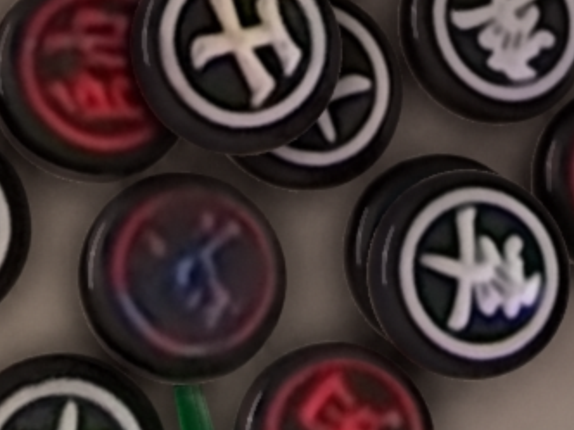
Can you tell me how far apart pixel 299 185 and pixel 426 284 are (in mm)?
35

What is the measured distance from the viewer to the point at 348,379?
0.361m

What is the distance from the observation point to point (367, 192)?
0.370 m

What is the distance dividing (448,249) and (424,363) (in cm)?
2.5

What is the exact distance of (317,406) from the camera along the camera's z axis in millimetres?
358

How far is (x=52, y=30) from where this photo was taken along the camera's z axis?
0.350 m

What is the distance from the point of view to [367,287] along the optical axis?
1.198ft

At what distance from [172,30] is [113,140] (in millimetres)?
26

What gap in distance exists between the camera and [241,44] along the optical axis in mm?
351

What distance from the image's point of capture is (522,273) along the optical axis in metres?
0.364

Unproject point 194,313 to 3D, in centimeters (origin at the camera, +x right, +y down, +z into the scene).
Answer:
(-1.9, 2.1, 35.2)

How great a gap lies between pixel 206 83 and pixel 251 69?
0.010 metres

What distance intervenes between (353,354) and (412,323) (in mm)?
16

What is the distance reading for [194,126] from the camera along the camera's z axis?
346 millimetres

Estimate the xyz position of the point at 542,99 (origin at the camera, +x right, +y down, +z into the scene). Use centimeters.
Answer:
(5.7, -2.6, 38.3)

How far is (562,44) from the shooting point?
0.386 m

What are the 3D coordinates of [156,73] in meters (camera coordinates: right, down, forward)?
(-0.027, -0.029, 0.344)
